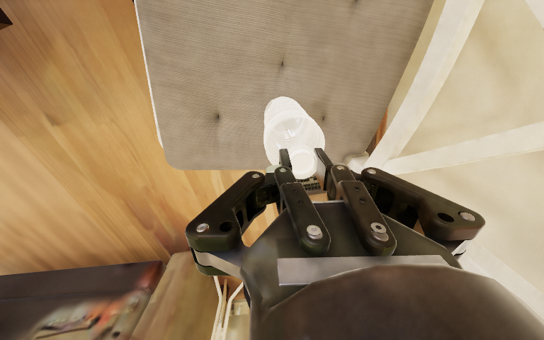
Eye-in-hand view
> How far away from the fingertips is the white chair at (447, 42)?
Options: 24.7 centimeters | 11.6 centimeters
24.7 centimeters
